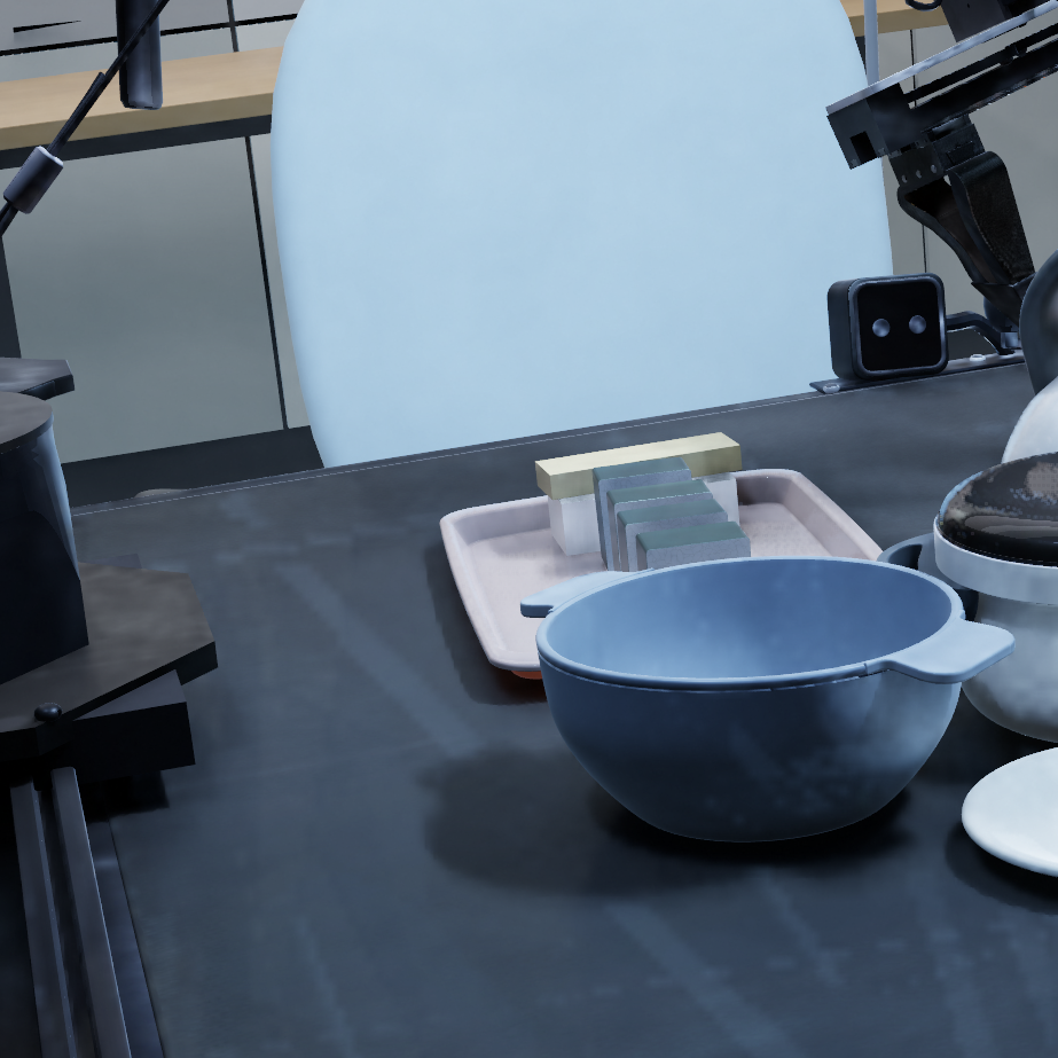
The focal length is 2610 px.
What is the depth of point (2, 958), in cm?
70.1
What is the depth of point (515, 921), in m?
0.69
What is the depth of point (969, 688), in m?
0.78
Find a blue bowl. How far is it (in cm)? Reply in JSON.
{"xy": [871, 674], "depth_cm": 68.6}
